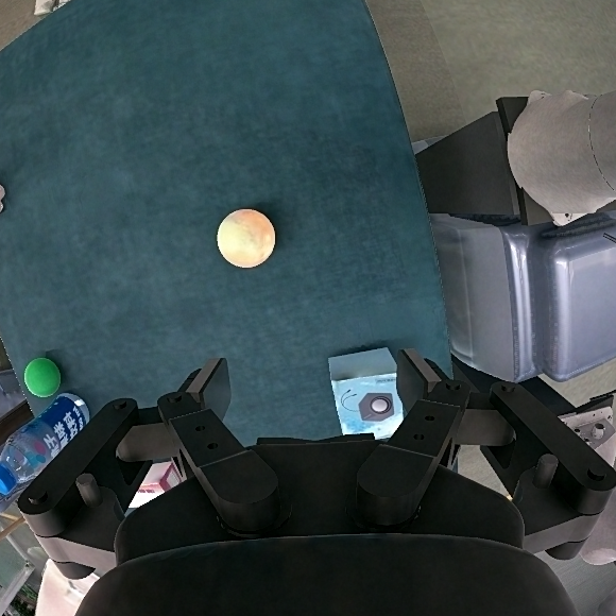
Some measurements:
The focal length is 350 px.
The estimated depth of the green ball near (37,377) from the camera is 40 cm.
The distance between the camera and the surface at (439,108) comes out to 101 cm.
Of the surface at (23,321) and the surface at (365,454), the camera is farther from the surface at (23,321).
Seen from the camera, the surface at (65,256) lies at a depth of 41 cm.
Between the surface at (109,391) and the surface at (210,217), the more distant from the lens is the surface at (109,391).
